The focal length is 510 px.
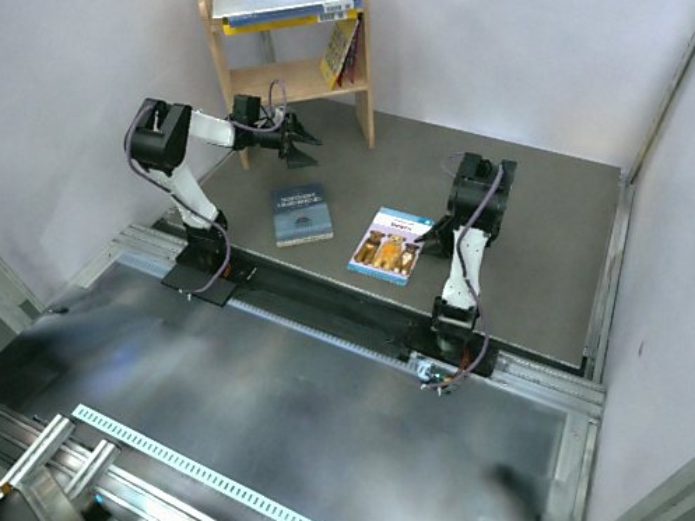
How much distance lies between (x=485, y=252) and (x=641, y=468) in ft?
2.19

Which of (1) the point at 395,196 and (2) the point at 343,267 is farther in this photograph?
(1) the point at 395,196

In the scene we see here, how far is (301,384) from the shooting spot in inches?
41.45

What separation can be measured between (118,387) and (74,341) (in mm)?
179

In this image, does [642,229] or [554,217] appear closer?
[642,229]

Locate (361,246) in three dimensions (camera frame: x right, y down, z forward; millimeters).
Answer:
(37, -36, 1290)

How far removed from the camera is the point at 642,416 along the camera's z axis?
72.8 centimetres

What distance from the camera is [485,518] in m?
0.86

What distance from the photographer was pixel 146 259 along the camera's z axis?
4.323 feet

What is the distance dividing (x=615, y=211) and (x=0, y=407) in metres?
1.52

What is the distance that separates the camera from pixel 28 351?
1158mm

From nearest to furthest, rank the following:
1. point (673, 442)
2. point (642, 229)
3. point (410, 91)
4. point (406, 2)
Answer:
point (673, 442), point (642, 229), point (406, 2), point (410, 91)

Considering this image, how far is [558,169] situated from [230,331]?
40.11 inches

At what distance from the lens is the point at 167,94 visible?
1.39 m

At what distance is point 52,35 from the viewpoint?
3.492 feet

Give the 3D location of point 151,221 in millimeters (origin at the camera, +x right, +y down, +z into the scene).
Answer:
(-556, -112, 1469)

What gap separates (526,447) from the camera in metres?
0.93

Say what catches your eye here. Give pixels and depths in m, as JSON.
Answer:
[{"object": "translucent binder", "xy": [230, 0], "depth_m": 1.243}, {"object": "yellow binder", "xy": [344, 16], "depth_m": 1.193}, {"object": "wooden shelf", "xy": [301, 71], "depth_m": 1.473}]
